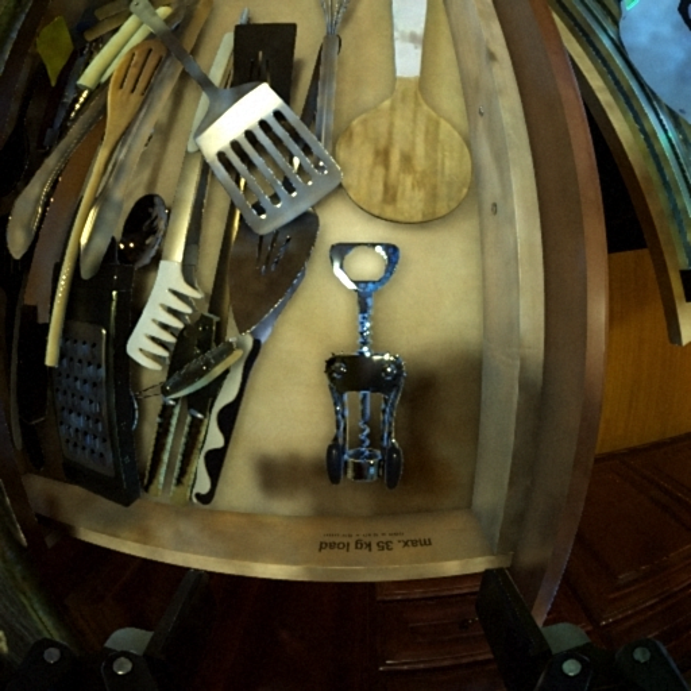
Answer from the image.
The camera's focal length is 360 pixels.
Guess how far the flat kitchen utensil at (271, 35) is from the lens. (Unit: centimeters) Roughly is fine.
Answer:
19 centimeters.
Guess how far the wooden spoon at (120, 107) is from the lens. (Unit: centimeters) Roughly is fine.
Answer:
21 centimeters.
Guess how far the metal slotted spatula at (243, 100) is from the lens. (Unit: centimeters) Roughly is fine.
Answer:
20 centimeters.
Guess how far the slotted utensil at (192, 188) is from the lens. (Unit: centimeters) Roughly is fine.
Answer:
22 centimeters.
